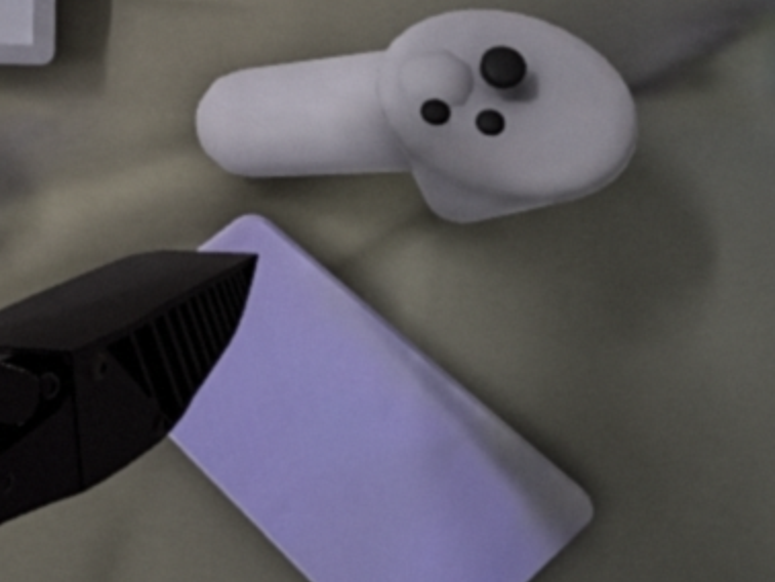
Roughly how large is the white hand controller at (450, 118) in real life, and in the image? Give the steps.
True size ≈ 12.3 cm
Opposite edges: (223, 169), (622, 81)
Size in the image = √((622 − 223)² + (169 − 81)²) = 409 px
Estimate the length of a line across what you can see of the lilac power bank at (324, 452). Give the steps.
True size ≈ 7.4 cm
Opposite edges: (254, 522), (426, 354)
Size in the image = √((426 − 254)² + (522 − 354)²) = 240 px
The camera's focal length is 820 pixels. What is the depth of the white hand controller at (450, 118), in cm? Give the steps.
Depth = focal length × true size ÷ size in the image = 820 × 12.3 ÷ 409 = 24.7 cm
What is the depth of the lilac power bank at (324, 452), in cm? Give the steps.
Depth = focal length × true size ÷ size in the image = 820 × 7.4 ÷ 240 = 25.3 cm
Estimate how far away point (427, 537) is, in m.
0.269
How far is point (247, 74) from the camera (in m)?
0.248
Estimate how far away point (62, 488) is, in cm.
11.8
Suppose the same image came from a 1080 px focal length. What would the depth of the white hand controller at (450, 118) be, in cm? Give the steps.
Depth = focal length × true size ÷ size in the image = 1080 × 12.3 ÷ 409 = 32.5 cm
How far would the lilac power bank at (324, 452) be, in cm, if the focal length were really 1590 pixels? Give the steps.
Depth = focal length × true size ÷ size in the image = 1590 × 7.4 ÷ 240 = 49.0 cm
